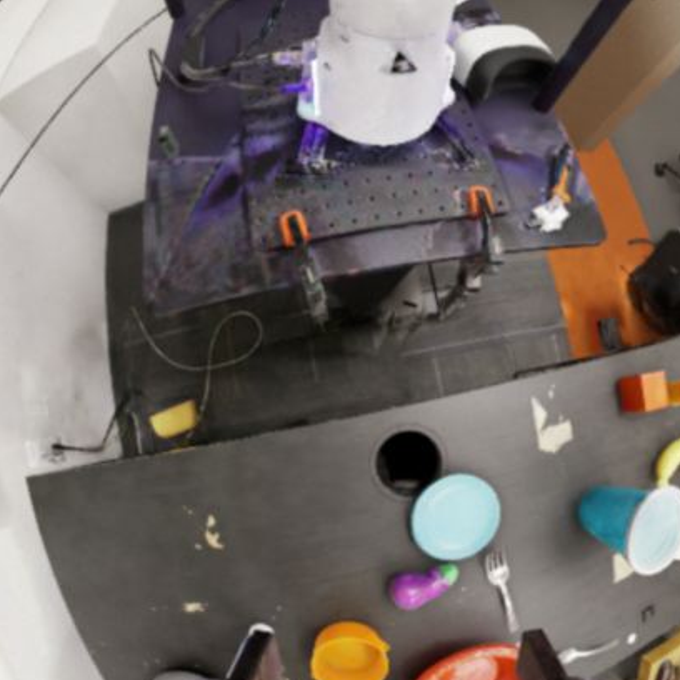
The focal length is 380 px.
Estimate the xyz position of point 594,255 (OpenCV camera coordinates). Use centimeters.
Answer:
(96.4, -34.9, 121.5)

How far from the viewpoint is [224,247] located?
1.377 feet

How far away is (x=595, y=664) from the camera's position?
322mm

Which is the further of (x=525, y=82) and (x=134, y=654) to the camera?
(x=525, y=82)

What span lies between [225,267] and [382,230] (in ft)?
0.593

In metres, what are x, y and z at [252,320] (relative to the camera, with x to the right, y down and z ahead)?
(-0.277, -0.062, 1.184)

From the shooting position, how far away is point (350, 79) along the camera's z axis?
1.011ft

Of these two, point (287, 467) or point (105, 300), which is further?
point (105, 300)

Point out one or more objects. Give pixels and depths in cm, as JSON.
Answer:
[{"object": "bar clamp", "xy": [294, 224], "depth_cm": 39.0}, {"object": "yellow block", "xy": [184, 414], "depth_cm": 106.9}, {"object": "light blue plate", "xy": [459, 530], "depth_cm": 36.5}, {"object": "teal cup", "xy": [624, 519], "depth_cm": 27.6}]

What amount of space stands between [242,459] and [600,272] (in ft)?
4.668

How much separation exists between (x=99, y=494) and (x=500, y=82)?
78.1cm

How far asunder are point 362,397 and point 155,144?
88.7cm

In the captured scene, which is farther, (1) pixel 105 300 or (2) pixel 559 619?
(1) pixel 105 300

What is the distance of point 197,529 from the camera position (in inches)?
14.81

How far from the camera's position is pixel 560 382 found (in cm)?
39.8

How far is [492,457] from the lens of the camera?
38.5 cm

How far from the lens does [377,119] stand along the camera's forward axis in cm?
34.8

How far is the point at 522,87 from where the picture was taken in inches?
17.61
